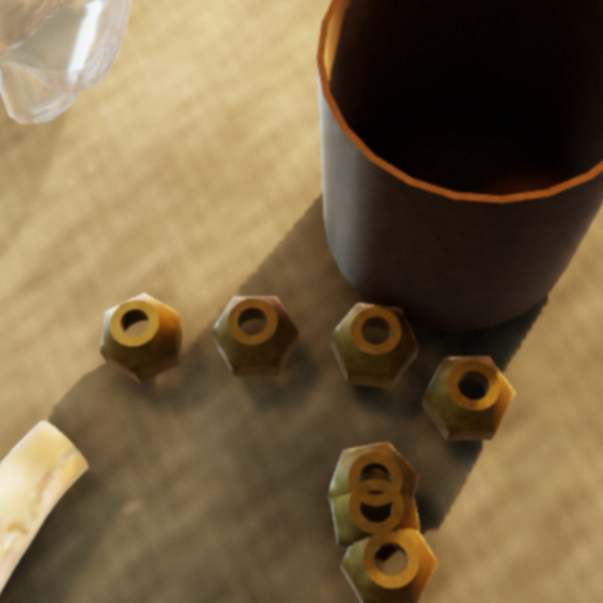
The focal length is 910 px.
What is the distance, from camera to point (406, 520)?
205 millimetres

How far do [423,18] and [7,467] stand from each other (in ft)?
0.477

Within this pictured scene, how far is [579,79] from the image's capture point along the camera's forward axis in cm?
22.0

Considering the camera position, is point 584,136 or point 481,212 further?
point 584,136

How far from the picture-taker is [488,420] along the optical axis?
21.5cm

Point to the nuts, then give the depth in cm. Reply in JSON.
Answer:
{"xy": [372, 518], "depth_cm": 20.6}

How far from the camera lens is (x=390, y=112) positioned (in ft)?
0.831

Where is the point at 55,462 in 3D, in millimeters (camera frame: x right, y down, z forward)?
(-58, 38, 212)

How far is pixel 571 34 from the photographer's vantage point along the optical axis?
212 mm

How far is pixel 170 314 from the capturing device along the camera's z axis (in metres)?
0.229

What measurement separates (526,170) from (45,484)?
0.487 ft

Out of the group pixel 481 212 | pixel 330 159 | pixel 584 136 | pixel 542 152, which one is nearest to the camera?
pixel 481 212

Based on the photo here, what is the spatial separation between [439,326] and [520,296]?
0.023 meters

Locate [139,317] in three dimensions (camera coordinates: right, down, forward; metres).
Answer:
(-0.041, 0.004, 0.229)

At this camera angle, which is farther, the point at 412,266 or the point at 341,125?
the point at 412,266

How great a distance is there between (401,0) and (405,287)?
6.6cm

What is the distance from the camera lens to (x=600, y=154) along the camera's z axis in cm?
21.8

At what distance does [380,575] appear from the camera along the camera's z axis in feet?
0.649

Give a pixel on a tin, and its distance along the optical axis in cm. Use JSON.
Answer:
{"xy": [459, 61], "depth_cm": 23.8}
